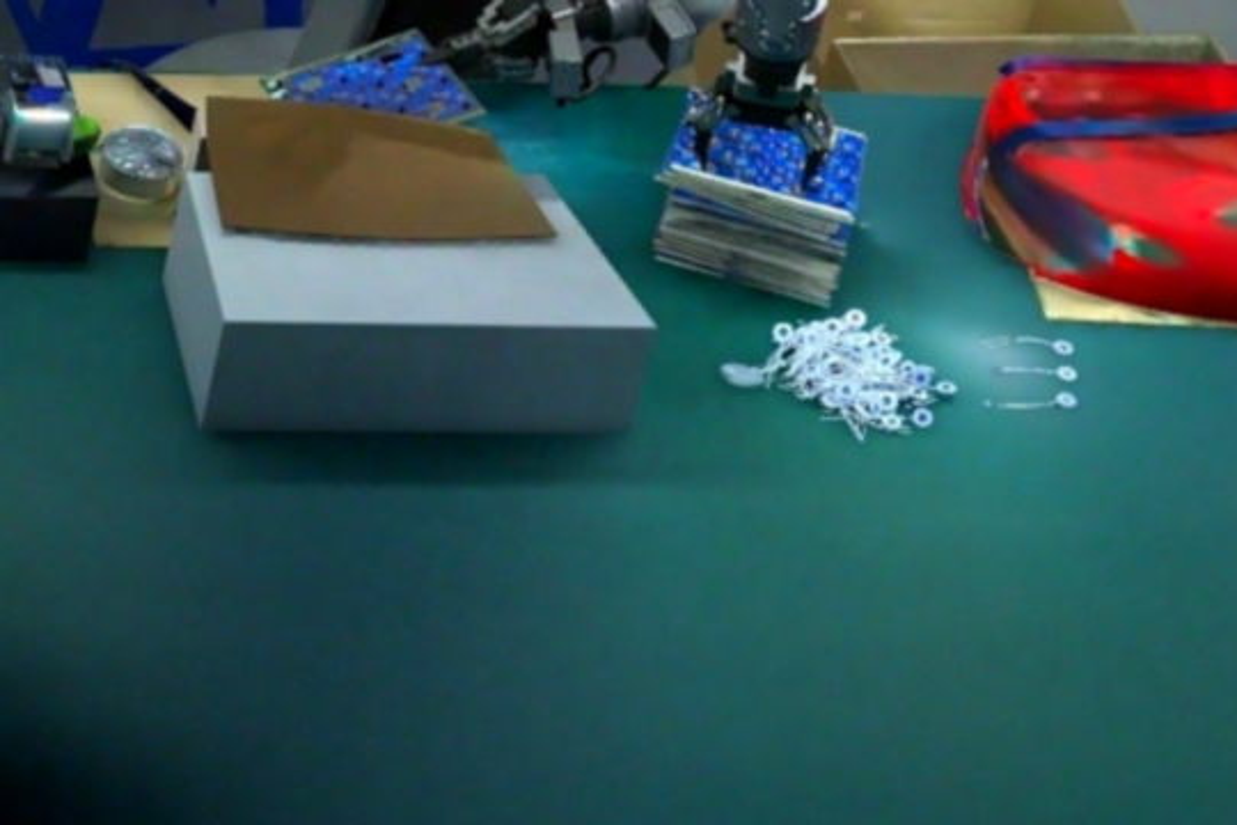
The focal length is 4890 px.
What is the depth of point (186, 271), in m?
4.184
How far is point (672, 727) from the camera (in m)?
3.995
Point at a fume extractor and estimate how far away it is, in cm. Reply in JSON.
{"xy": [349, 241], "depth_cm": 417.3}
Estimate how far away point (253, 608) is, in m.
3.985
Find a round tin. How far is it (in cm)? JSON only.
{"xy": [131, 163], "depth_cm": 430.4}
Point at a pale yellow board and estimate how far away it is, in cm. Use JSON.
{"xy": [1077, 308], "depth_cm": 454.2}
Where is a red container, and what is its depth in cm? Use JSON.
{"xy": [1164, 200], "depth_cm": 455.6}
